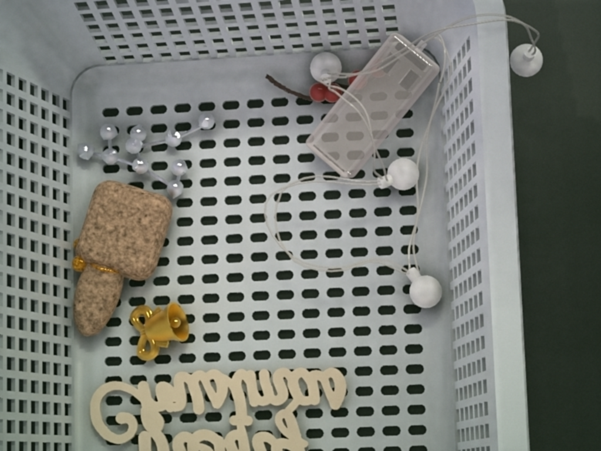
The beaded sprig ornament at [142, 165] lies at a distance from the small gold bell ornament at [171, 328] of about 91 mm.
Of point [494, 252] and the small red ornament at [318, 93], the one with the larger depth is the small red ornament at [318, 93].
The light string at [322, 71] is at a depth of 836 mm.
